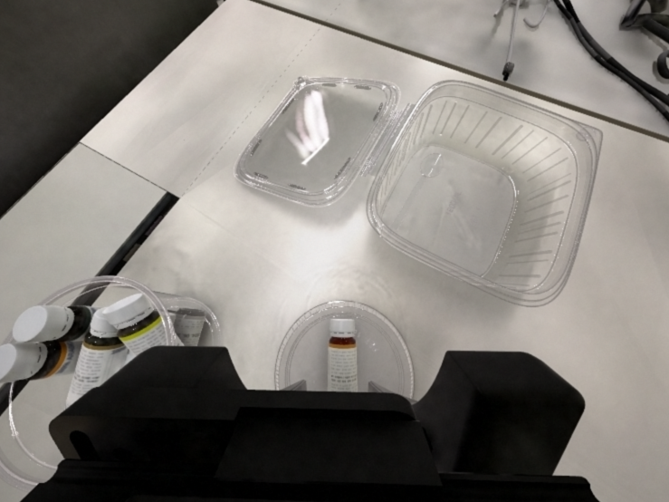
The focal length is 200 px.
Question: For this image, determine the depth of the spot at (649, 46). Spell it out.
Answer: Two hundred eighty-two millimetres.

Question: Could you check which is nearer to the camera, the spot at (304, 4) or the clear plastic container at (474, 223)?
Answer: The clear plastic container at (474, 223).

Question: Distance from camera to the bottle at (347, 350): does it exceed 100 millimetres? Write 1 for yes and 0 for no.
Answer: 1

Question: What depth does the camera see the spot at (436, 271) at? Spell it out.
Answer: Two hundred five millimetres.

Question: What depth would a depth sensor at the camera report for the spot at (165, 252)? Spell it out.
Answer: Two hundred seventeen millimetres.

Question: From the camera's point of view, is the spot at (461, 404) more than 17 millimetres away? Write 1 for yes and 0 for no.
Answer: 1

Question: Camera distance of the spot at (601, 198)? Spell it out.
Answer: Two hundred twenty-two millimetres.

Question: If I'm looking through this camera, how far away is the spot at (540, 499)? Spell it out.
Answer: Twenty-eight millimetres.

